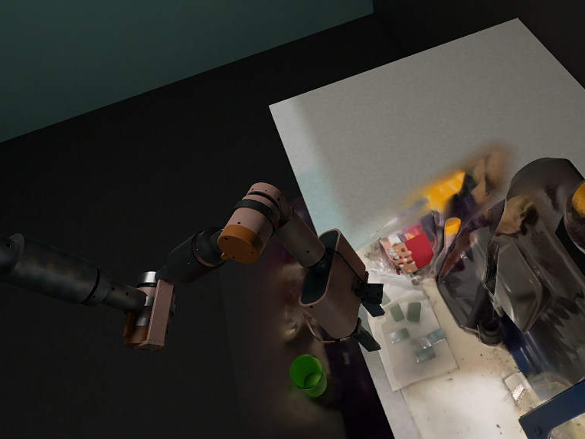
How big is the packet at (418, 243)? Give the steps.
Actual size ≈ 10.2 cm
Edge pixels: (389, 259), (437, 233)
Size in pixels = √((437 - 389)² + (259 - 233)²) = 55 px
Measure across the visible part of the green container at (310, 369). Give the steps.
Actual size ≈ 8.7 cm
Edge pixels: (290, 380), (324, 371)
Size in pixels = √((324 - 290)² + (380 - 371)²) = 35 px
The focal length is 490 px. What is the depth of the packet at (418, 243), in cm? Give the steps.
Depth = focal length · actual size / size in pixels = 490 · 10.2 / 55 = 90.9 cm
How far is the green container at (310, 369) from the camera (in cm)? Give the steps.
Depth = focal length · actual size / size in pixels = 490 · 8.7 / 35 = 121.8 cm
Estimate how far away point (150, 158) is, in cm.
225.5
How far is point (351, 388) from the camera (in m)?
1.339
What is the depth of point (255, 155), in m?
2.172
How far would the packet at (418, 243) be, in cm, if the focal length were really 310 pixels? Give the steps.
Depth = focal length · actual size / size in pixels = 310 · 10.2 / 55 = 57.5 cm
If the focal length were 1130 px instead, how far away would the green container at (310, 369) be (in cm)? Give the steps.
Depth = focal length · actual size / size in pixels = 1130 · 8.7 / 35 = 280.9 cm
